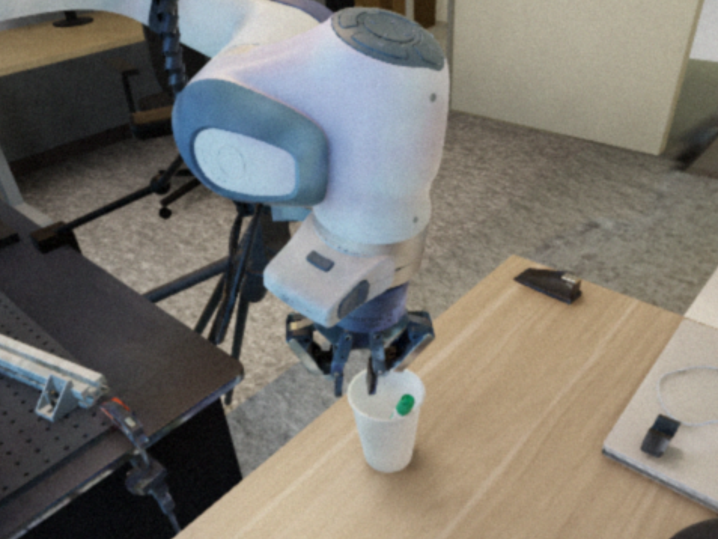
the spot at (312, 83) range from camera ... 14 inches
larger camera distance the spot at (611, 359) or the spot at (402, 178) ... the spot at (611, 359)
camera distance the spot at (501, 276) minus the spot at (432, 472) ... 13 inches
